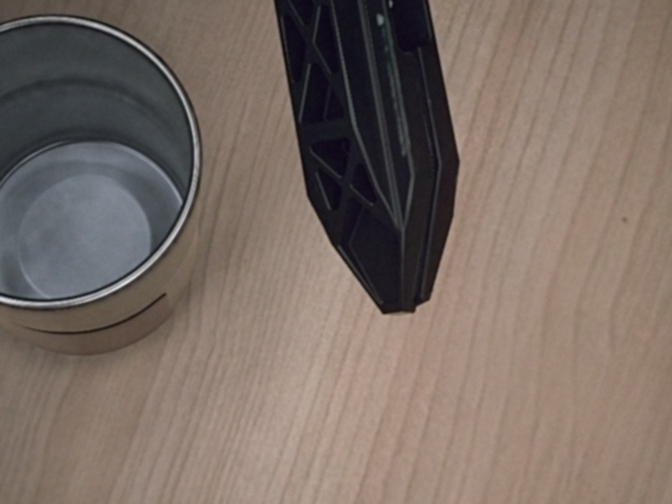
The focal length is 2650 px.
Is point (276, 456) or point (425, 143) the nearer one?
point (425, 143)

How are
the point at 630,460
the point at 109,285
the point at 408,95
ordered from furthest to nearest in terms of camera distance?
the point at 630,460
the point at 109,285
the point at 408,95

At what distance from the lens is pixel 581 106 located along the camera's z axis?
2.477 ft

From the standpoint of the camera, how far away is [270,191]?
751 mm

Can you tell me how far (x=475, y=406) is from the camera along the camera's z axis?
734 millimetres

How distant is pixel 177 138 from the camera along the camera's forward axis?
0.710 meters

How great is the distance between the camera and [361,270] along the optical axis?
1.806 ft

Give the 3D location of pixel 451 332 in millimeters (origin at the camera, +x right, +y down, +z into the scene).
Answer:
(32, 23, 739)

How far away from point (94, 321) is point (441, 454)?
108 millimetres

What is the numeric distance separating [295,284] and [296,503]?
0.062m

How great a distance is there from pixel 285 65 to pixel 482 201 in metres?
0.214

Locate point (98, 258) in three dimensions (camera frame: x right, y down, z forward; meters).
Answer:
(-0.067, 0.002, 0.745)

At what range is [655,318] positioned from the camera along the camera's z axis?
2.425ft

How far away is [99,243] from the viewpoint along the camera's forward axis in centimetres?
74.6

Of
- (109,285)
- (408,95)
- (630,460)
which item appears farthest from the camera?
(630,460)

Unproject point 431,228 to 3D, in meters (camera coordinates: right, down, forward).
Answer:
(0.020, -0.005, 0.548)

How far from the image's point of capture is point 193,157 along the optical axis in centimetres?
66.6

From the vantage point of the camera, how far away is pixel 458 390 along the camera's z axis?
735 millimetres

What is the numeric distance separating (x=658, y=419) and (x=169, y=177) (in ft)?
0.503

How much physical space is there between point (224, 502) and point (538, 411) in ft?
0.297

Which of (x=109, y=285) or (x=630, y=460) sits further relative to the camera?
(x=630, y=460)

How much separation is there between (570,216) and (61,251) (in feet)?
0.473

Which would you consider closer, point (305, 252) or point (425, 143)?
point (425, 143)
